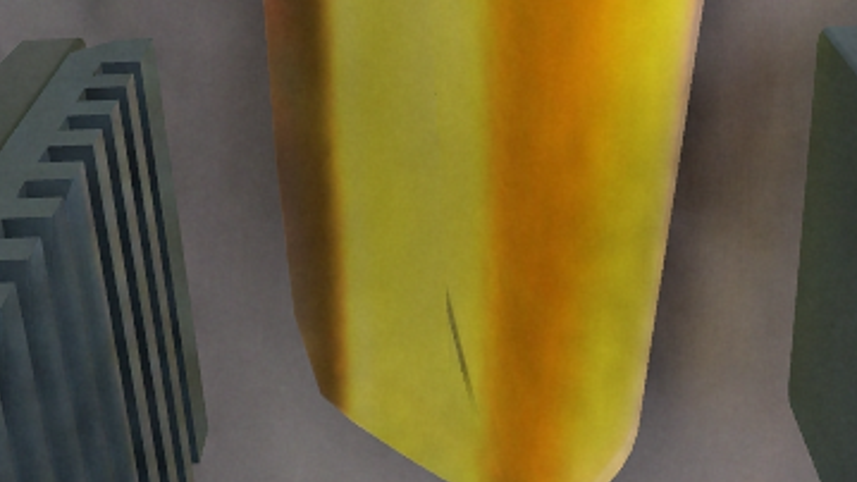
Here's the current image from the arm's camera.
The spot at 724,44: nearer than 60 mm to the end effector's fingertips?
yes
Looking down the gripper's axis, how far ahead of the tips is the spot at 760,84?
about 18 mm
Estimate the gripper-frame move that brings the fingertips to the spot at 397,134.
left by 5 mm, up by 4 mm, forward by 6 mm
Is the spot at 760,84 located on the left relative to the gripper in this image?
no
